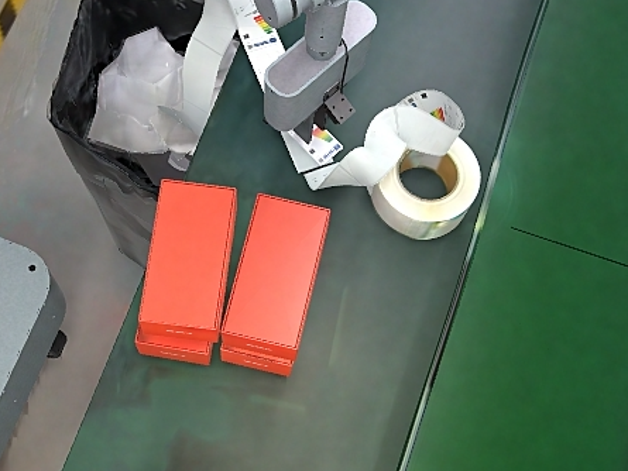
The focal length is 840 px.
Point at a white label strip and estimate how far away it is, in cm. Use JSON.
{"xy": [233, 6], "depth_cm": 115.6}
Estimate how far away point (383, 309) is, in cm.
110.3
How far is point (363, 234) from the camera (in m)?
1.128
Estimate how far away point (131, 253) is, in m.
1.782
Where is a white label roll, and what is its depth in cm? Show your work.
Pixel: (414, 127)
Opposite edges: (368, 127), (452, 229)
Span in pixels = sqrt((452 - 368)^2 + (229 - 127)^2) = 132 px
Physical span: about 17.7 cm
Distance from the camera = focal length * physical span / span in pixels = 840 * 17.7 / 132 = 112.6 cm
